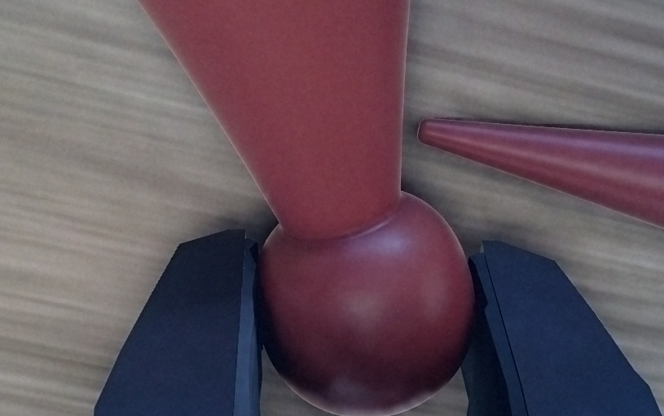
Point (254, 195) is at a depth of 148 mm.
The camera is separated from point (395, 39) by 113 mm.
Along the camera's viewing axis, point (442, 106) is 145 mm out.
